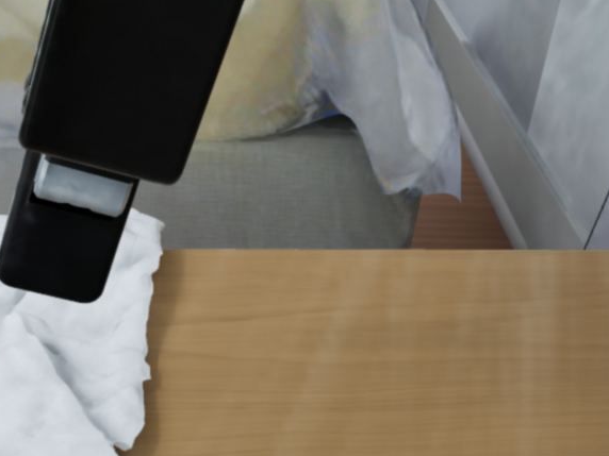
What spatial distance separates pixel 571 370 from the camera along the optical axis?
19.56 inches

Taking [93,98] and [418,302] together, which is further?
[418,302]

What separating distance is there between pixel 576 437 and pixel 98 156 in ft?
1.022

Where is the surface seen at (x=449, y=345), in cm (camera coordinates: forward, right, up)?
(50.0, 6.0, -4.9)

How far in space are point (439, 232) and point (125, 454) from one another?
1.574 metres

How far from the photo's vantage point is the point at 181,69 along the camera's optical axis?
0.620 feet

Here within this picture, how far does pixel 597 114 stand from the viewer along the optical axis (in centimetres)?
172.9

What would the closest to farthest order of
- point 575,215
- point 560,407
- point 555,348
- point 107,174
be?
point 107,174 < point 560,407 < point 555,348 < point 575,215

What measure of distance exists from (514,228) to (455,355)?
4.948 feet

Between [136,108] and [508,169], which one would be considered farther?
[508,169]

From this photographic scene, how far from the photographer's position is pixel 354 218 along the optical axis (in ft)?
4.546

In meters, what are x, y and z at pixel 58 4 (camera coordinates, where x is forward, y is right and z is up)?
(0.182, -0.037, 0.033)

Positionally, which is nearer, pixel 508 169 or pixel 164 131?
pixel 164 131

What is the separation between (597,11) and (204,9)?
5.363 feet

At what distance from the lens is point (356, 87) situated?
1346mm

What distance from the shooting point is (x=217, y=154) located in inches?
51.67

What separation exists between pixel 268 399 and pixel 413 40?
90.7cm

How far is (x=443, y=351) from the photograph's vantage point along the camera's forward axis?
1.630ft

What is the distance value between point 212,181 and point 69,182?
111.6cm

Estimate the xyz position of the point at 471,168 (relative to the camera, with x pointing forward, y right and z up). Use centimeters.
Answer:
(215.3, 29.3, 10.5)

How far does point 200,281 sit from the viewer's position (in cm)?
51.7

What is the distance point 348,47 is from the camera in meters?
1.330

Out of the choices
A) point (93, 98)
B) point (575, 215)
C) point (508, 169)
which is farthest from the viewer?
point (508, 169)
